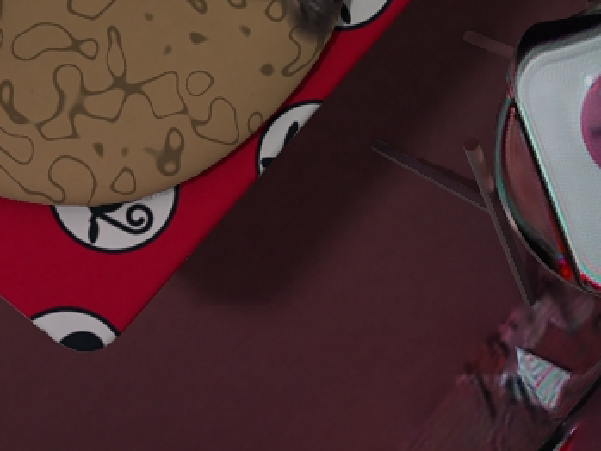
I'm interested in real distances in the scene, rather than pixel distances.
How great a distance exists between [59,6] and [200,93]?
0.142m

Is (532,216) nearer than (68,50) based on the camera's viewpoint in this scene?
No

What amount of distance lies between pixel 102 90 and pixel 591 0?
56.9 centimetres

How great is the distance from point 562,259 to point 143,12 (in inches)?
20.47

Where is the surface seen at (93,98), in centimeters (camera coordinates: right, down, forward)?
(-18.1, -11.1, 93.4)

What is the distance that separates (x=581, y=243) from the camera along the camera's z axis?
1117 mm

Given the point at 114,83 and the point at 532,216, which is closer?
the point at 114,83

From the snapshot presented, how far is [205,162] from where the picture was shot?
0.967 metres

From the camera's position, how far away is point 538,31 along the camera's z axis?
1.108m

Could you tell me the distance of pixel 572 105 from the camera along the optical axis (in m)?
1.115

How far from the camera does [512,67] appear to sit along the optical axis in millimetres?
1106

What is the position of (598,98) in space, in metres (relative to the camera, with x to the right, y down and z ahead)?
(0.318, -0.135, 1.120)

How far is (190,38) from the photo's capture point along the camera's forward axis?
0.950 metres

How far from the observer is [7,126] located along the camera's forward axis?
92.3 cm

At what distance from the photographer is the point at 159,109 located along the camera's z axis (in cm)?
94.5

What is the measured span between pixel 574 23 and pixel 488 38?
1.472 feet

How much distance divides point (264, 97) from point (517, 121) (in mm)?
311

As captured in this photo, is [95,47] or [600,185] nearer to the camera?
[95,47]

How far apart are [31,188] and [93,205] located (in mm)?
56

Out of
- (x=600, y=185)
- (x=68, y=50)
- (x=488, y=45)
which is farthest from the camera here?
(x=488, y=45)

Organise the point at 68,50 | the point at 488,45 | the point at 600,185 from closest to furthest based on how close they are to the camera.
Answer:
the point at 68,50, the point at 600,185, the point at 488,45

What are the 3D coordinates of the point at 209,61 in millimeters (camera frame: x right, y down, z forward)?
(-82, -148, 954)

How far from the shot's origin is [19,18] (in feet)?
3.030
